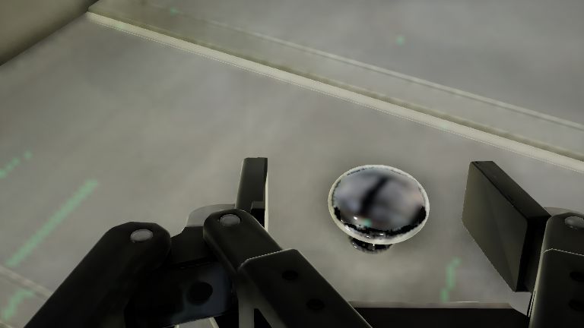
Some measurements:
How far should I advance the hand so its fingertips are level with the point at <557, 111>? In inches, please.
=> 2.3 in.
would 3 in of forward travel leave the gripper short of the point at <531, 159>
=> No.
For the gripper to line up with the point at <557, 111>, what vertical move in the tool frame is needed? In inches, please.
=> Up 0.2 in.
Is the point at <91, 42> positioned less than 20 in from the arm's fingertips?
=> Yes.
L/R offset to the point at <557, 111> from the tips? In inches, please.
=> Right 3.5 in.
